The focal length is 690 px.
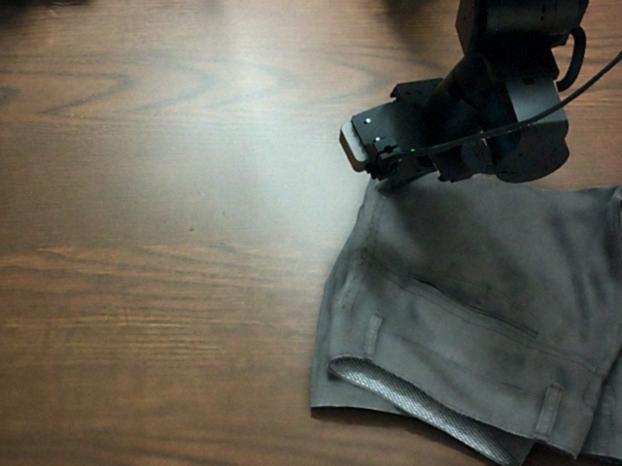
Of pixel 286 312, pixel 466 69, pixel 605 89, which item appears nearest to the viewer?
pixel 466 69

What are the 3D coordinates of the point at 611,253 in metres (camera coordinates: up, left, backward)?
(-0.020, -0.287, -0.659)

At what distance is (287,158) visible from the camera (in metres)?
0.774

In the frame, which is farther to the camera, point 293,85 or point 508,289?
point 293,85

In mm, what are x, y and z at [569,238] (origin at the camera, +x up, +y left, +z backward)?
(-5, -256, -686)

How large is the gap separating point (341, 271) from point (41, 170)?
36.3cm

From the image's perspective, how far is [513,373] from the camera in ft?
2.018

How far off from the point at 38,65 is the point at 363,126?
47.3 centimetres

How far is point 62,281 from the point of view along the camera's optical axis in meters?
0.708

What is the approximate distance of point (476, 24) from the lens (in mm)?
507

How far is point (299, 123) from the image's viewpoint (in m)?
0.798

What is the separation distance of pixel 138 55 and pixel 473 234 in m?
0.469

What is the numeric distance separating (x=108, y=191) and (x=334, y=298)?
0.927 feet

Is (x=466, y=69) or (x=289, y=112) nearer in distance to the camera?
(x=466, y=69)

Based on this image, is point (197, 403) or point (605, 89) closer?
point (197, 403)

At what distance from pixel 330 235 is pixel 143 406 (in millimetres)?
251

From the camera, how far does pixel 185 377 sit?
0.653 metres

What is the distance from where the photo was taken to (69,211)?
0.750 m

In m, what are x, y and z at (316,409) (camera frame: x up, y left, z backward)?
(-0.162, -0.005, -0.634)

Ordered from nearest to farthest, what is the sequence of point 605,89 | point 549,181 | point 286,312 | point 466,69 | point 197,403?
point 466,69
point 197,403
point 286,312
point 549,181
point 605,89

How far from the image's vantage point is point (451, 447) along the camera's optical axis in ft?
2.011

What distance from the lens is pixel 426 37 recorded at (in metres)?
0.857

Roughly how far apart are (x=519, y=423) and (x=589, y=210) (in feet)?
0.763
